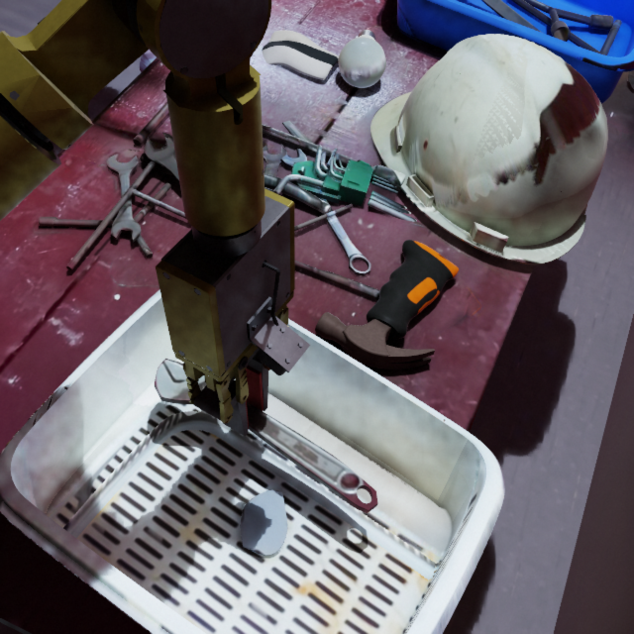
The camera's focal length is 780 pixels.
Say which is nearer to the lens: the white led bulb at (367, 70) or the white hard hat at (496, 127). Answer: the white hard hat
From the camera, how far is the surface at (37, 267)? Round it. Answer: 0.77 meters
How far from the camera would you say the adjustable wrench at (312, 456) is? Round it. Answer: 0.63 meters
